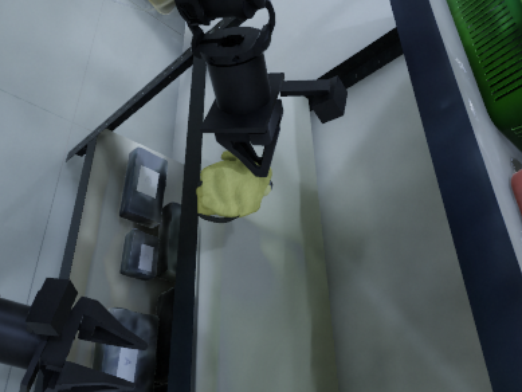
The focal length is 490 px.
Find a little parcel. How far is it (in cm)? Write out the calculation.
Pixel: (148, 246)
Edges: (137, 279), (144, 232)
Span in the image = √((144 - 137)² + (279 - 232)²) = 48 px
Physical span ≈ 10.5 cm
Distance = focal length · physical span / span in the image = 490 · 10.5 / 48 = 107.2 cm
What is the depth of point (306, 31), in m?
1.31
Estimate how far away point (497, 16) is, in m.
0.59
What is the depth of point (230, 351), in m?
0.68
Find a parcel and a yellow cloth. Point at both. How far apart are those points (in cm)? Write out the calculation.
Parcel: pixel (142, 177), depth ≈ 118.4 cm
Yellow cloth: pixel (235, 200), depth ≈ 56.2 cm
Offset in the image plane ≈ 28.3 cm
Depth offset = 118.4 - 56.2 = 62.2 cm
Distance = √(offset in the image plane² + depth offset²) = √(28.3² + 62.2²) = 68.3 cm
